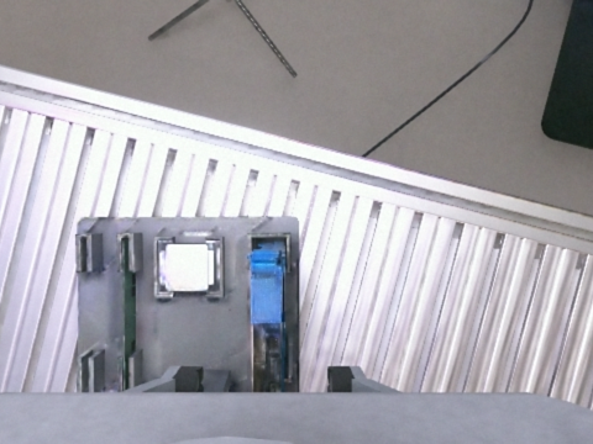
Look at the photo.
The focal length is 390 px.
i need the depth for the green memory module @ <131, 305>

Close to 35.1 cm.

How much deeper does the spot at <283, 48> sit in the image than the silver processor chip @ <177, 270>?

83.4 cm farther.

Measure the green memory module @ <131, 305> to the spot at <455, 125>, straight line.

Around 112.1 cm.

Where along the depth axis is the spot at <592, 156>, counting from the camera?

The spot at <592, 156> sits about 121.9 cm away.

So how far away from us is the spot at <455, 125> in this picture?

The depth is 120.4 cm.

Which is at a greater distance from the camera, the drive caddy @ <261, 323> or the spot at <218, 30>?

That would be the spot at <218, 30>.

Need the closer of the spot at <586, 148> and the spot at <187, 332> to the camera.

Going with the spot at <187, 332>.

